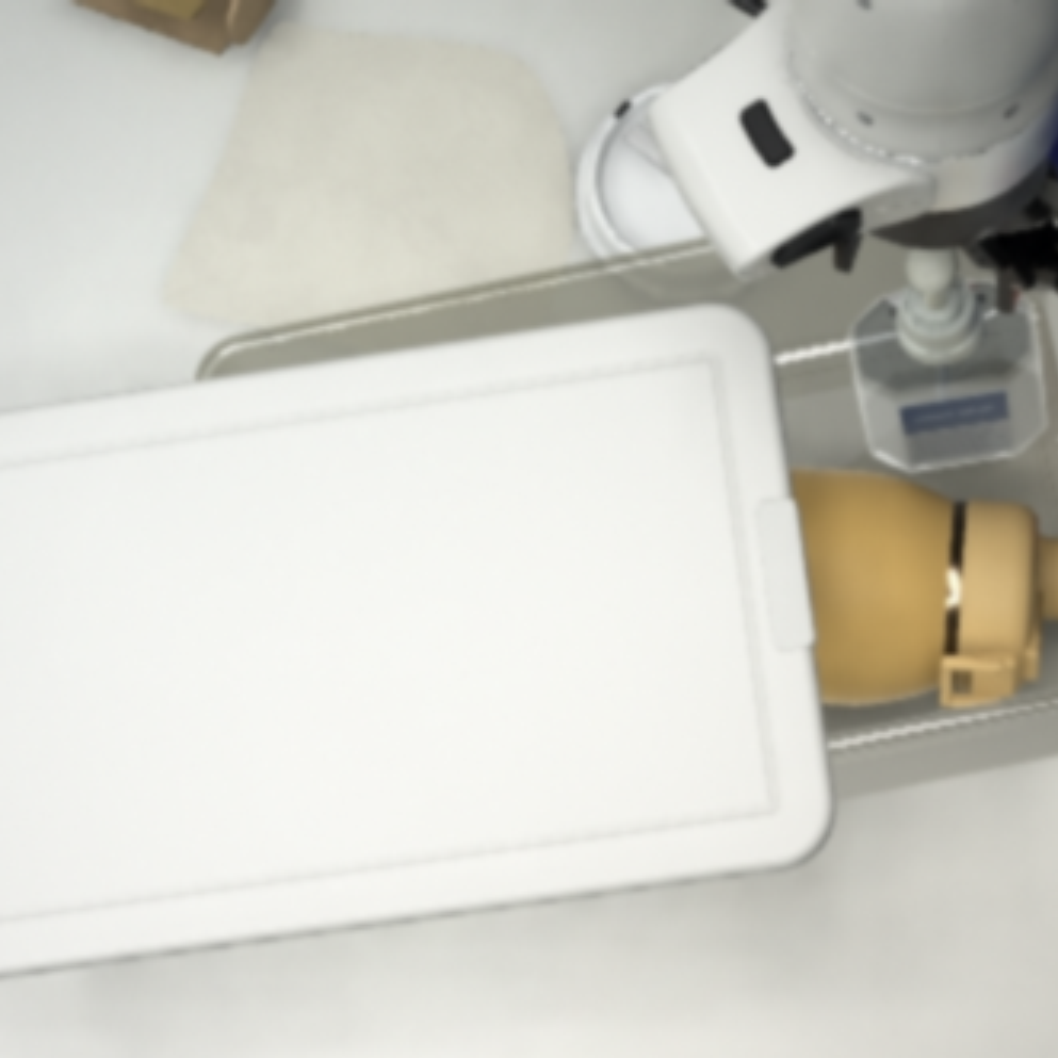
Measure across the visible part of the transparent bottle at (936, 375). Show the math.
True span ≈ 6.7 cm
Endpoints: (857, 389), (1041, 358)
Span in the image = sqrt((1041 - 857)^2 + (389 - 358)^2) = 187 px
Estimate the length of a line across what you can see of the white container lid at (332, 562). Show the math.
True span ≈ 20.3 cm
Endpoints: (305, 364), (383, 926)
Span in the image = sqrt((383 - 305)^2 + (926 - 364)^2) = 567 px
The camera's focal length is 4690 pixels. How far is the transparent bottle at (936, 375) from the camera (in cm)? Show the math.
Distance = focal length * true span / span in the image = 4690 * 6.7 / 187 = 168.0 cm
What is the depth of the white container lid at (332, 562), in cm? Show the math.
Distance = focal length * true span / span in the image = 4690 * 20.3 / 567 = 167.9 cm
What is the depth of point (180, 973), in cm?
175.9
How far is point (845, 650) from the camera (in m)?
1.686
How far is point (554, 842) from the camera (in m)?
1.629
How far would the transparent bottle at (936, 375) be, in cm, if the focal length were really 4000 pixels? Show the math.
Distance = focal length * true span / span in the image = 4000 * 6.7 / 187 = 143.3 cm
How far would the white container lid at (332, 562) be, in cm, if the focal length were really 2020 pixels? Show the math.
Distance = focal length * true span / span in the image = 2020 * 20.3 / 567 = 72.3 cm
